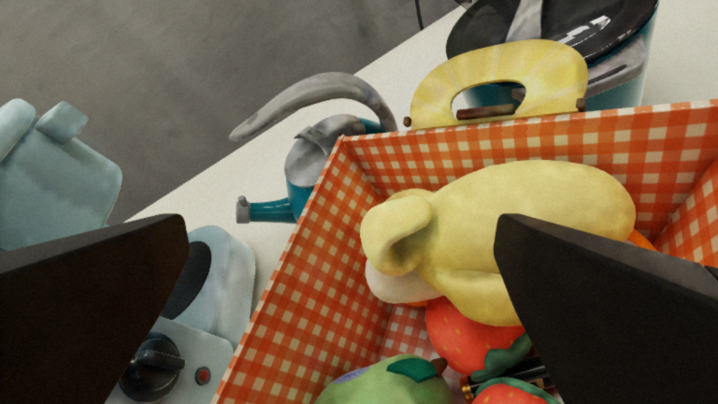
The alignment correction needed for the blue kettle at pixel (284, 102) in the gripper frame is 43 mm to the left and 18 mm up.
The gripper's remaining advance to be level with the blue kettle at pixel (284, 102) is 156 mm.
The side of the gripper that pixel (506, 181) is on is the right.
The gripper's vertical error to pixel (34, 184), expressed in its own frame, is 20 mm down.
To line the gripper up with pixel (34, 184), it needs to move 168 mm to the left.
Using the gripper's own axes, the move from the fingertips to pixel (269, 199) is 96 mm to the left, 98 mm down and 293 mm forward.
